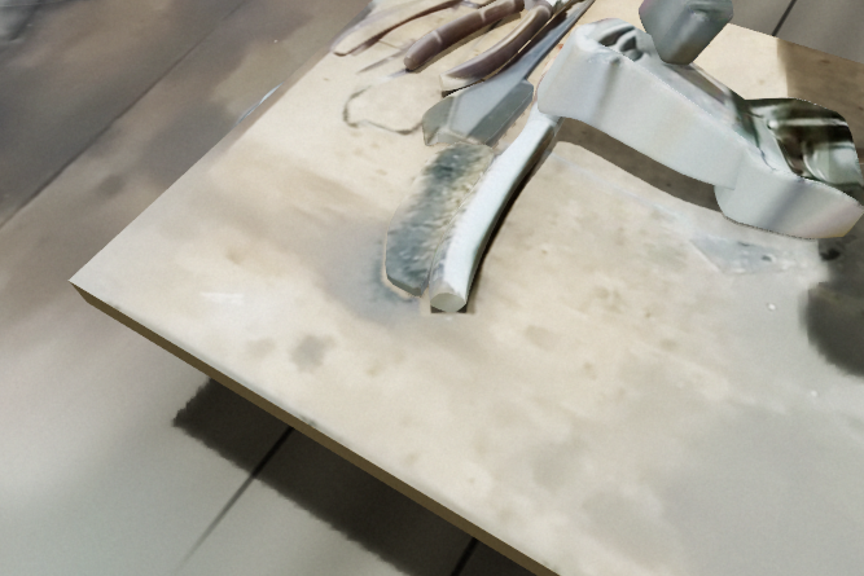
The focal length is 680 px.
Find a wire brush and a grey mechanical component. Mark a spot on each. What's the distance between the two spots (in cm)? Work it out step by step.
Wire brush: pixel (446, 254), depth: about 39.5 cm
Grey mechanical component: pixel (601, 87), depth: about 43.1 cm
Offset in the image plane: about 14.7 cm
Depth offset = 43.1 - 39.5 = 3.6 cm
Straight-line distance = sqrt(offset in the image plane^2 + depth offset^2) = sqrt(14.7^2 + 3.6^2) = 15.1 cm
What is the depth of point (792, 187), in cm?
39.5
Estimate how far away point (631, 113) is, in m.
0.428
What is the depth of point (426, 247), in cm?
41.1
